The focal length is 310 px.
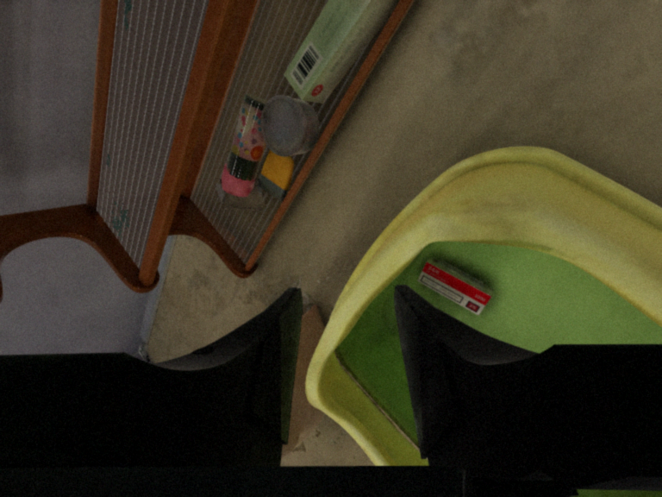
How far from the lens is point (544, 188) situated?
168mm

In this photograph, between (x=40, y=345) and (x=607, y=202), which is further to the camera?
(x=40, y=345)

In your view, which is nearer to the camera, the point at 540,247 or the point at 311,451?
the point at 540,247

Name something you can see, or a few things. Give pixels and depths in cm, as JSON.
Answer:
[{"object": "bottle", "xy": [252, 144], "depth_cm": 37.0}, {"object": "grey round container", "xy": [307, 106], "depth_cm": 33.8}]

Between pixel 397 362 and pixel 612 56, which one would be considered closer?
pixel 612 56

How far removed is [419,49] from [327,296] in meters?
0.310

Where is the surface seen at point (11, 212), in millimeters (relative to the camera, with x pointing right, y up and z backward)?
(-412, 46, -403)

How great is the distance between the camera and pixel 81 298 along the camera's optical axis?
0.604 metres

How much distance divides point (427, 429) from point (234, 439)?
6.2cm

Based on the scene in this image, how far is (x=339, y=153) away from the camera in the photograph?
0.371 meters

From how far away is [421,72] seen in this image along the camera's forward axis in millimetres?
298

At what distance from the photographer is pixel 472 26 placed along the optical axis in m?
0.267

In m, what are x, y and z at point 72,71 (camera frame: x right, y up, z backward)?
(-0.286, 0.196, -0.347)

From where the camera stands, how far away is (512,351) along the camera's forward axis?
71mm

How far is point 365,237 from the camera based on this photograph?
385 mm

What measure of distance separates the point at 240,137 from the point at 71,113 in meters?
0.206

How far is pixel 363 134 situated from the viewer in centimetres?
34.8

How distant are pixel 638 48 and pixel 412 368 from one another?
281 millimetres
